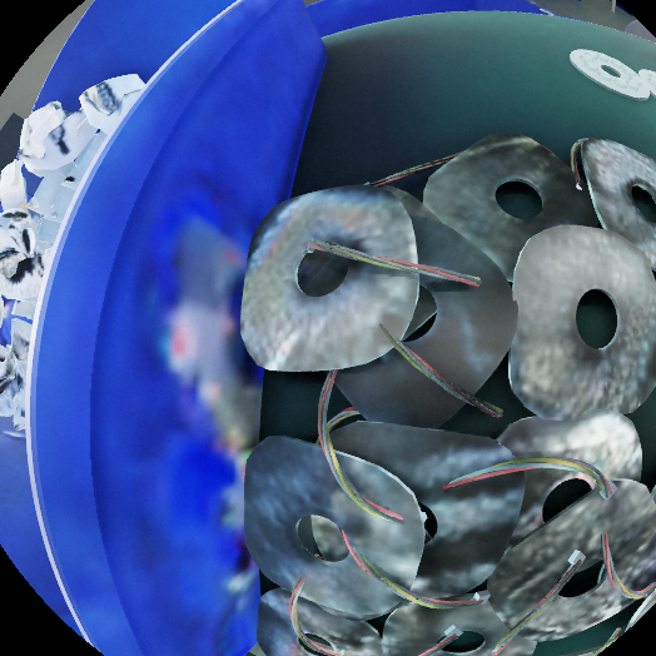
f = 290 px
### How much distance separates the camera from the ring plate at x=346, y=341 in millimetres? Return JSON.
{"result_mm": 74}

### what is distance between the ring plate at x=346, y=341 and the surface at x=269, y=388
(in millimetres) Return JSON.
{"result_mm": 47}

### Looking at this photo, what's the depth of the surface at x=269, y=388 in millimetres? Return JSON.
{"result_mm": 107}

